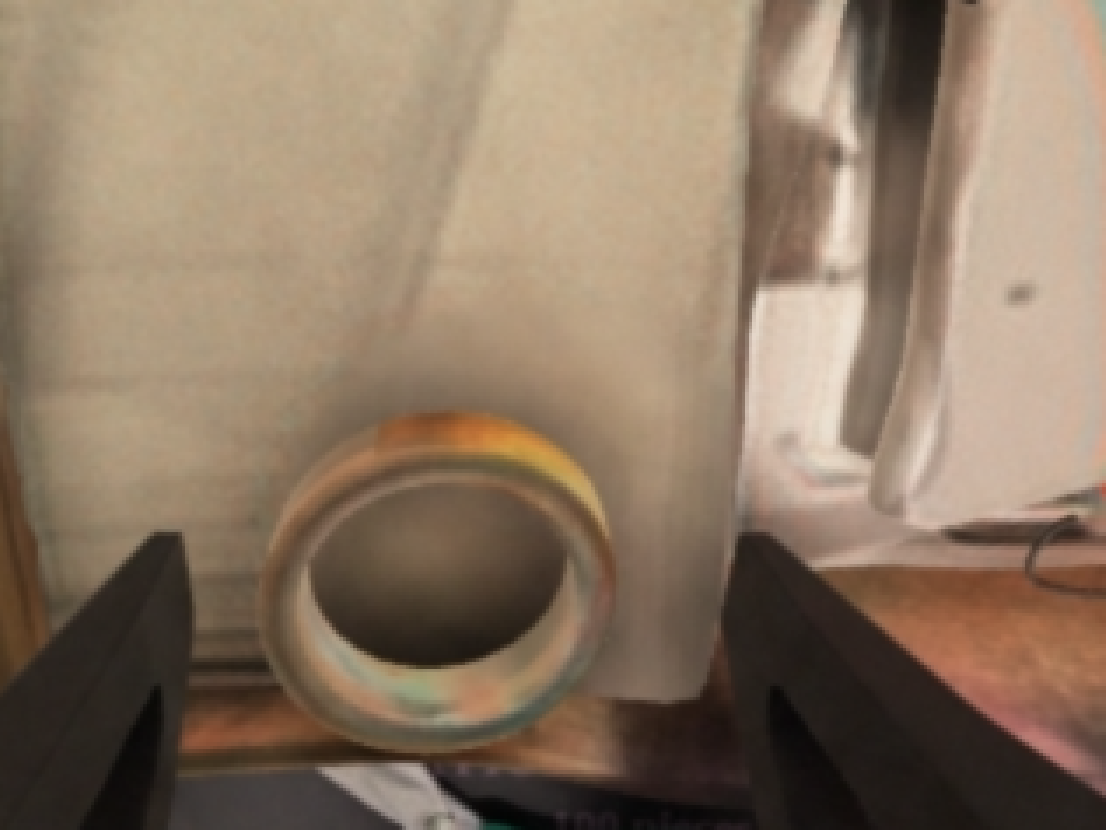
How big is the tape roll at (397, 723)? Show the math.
Actual size ≈ 4.0 cm
Opposite edges: (259, 626), (608, 539)
Size in the image = √((608 − 259)² + (626 − 539)²) = 360 px
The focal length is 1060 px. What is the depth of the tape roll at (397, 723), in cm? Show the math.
Distance from the camera = focal length × actual size ÷ size in the image = 1060 × 4.0 ÷ 360 = 11.8 cm
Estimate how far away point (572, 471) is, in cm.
11.9
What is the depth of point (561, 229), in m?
0.122
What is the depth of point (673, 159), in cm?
11.9
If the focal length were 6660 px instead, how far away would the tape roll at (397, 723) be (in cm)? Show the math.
Distance from the camera = focal length × actual size ÷ size in the image = 6660 × 4.0 ÷ 360 = 74.0 cm
